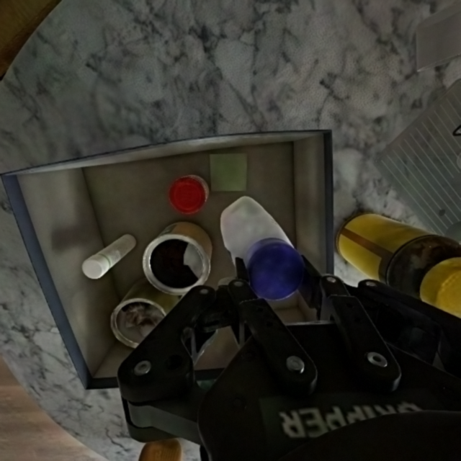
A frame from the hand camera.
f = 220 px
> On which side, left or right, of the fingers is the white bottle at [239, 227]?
left
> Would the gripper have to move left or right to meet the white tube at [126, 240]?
left
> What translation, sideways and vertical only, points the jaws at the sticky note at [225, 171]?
left: 1.1 in and up: 2.6 in
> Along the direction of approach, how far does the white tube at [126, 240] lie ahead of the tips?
roughly 6.1 in
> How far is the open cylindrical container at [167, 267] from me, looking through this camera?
roughly 13.1 in
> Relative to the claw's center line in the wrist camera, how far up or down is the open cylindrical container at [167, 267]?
down: 2.9 in
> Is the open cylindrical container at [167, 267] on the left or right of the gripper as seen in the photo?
left
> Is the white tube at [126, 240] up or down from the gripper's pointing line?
down
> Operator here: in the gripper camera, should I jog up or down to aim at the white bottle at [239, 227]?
up
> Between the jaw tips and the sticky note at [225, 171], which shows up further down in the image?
the jaw tips
